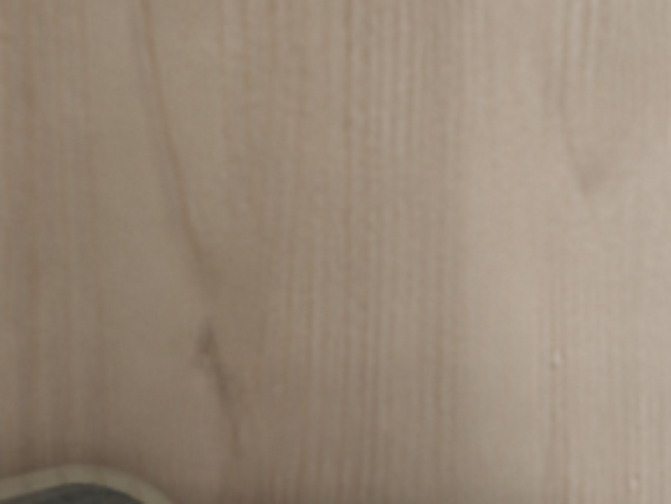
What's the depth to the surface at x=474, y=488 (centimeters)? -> 31.6 cm
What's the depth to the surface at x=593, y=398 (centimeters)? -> 31.8 cm
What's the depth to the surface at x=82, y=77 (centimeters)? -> 31.0 cm
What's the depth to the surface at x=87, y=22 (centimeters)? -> 31.0 cm
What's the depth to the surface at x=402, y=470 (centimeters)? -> 31.4 cm
